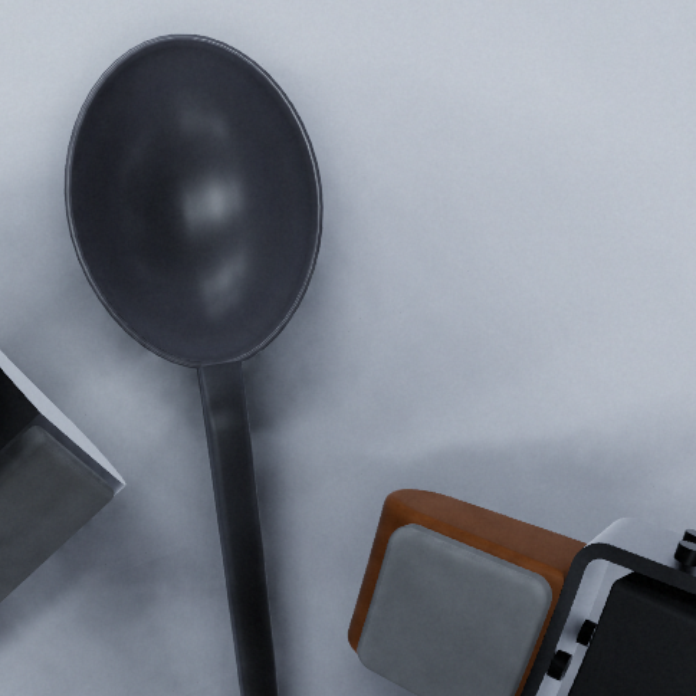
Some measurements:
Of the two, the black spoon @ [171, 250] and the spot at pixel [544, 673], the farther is the black spoon @ [171, 250].
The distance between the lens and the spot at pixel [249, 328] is 0.116 m.
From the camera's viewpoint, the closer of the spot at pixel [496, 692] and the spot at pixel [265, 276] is the spot at pixel [496, 692].
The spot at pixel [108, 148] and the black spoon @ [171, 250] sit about 0.021 m from each other.
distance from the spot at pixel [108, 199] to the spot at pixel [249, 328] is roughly 0.032 m
